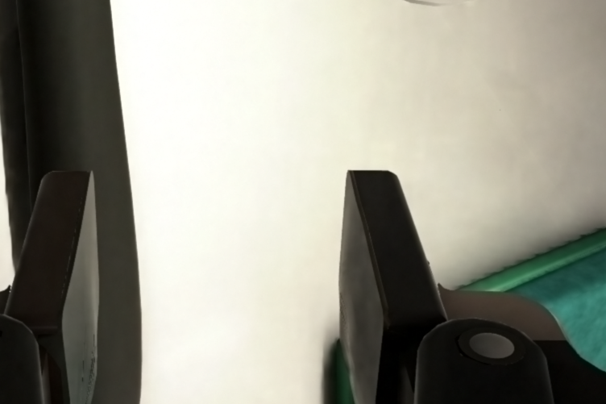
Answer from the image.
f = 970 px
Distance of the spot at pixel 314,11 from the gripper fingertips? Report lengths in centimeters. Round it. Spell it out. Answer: nine centimetres
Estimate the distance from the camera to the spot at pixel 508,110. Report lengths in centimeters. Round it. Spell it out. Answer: twenty-six centimetres
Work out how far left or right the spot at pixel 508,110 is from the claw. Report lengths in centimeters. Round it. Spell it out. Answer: eight centimetres right
